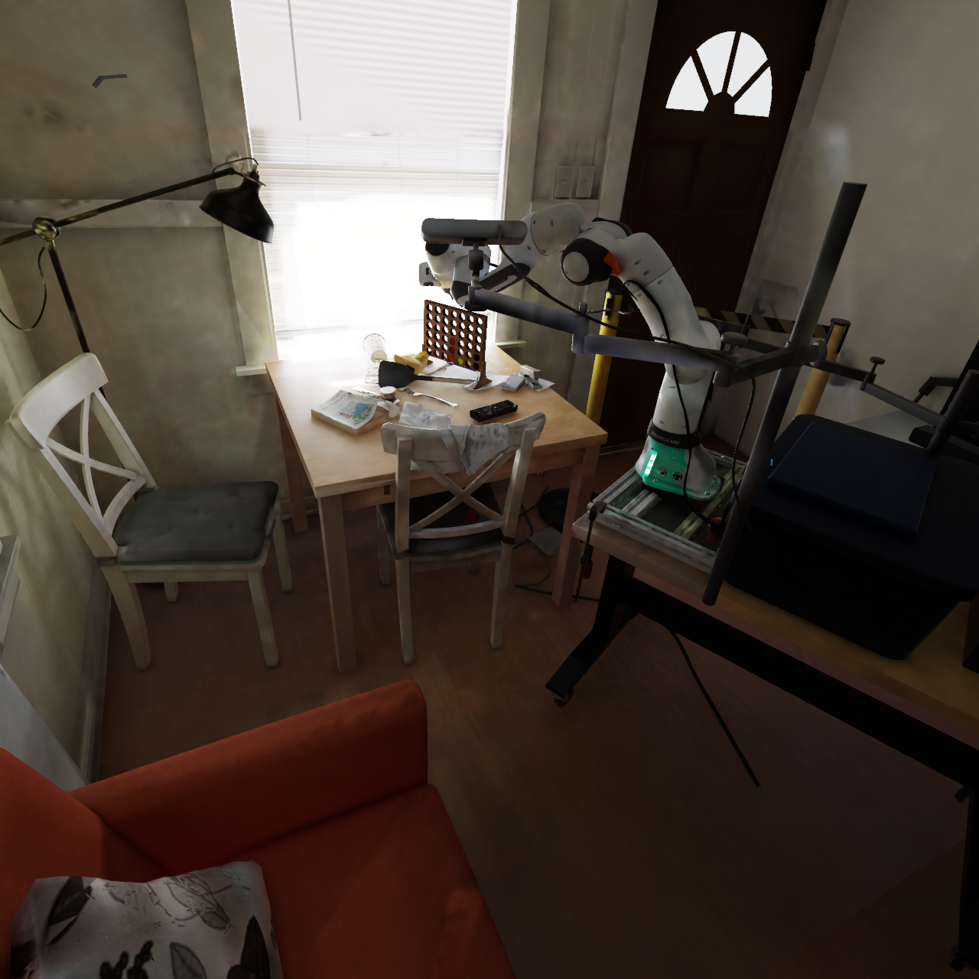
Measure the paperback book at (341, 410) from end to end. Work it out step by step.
Physical size ≈ 22.1 cm
Edge pixels: (317, 405), (386, 421)
Size in the image = √((386 - 317)² + (421 - 405)²) = 71 px
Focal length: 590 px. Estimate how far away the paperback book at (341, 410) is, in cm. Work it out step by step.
Distance from the camera = focal length × physical size / size in the image = 590 × 22.1 / 71 = 183.6 cm
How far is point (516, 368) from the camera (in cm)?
225.6
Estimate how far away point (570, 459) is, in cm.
186.6
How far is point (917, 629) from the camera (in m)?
1.09
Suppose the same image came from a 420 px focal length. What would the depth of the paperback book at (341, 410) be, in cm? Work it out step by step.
Distance from the camera = focal length × physical size / size in the image = 420 × 22.1 / 71 = 130.7 cm
